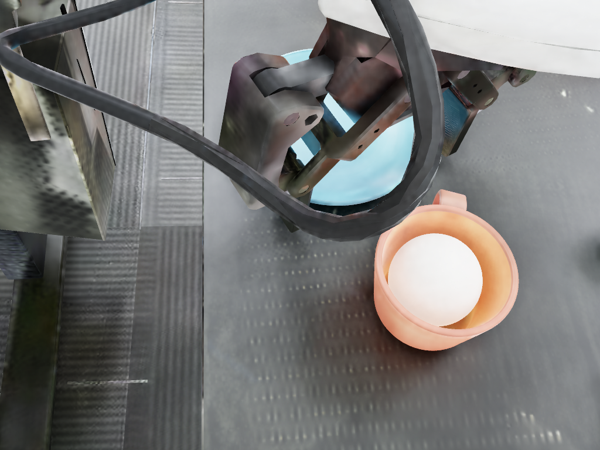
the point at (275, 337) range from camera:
295 mm
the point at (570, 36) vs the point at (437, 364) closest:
the point at (570, 36)
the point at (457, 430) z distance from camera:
282 mm
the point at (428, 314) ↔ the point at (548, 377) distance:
69 mm
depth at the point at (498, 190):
345 mm
